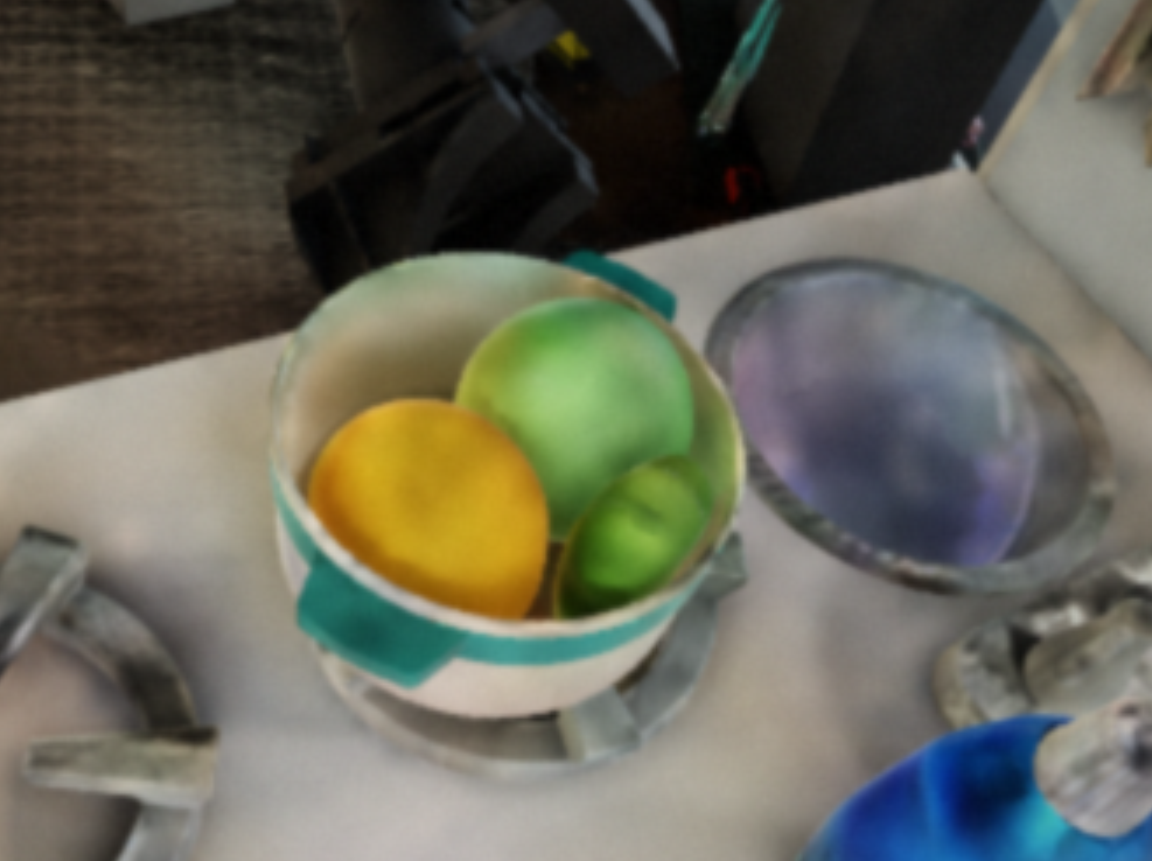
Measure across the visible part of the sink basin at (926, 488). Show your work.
True size: about 16.5 cm
Edge pixels: (710, 327), (1106, 524)
Apparent size = sqrt((1106 - 710)^2 + (524 - 327)^2) = 442 px
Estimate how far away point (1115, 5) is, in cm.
46.7
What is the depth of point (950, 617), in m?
0.404
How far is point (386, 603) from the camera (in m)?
0.270
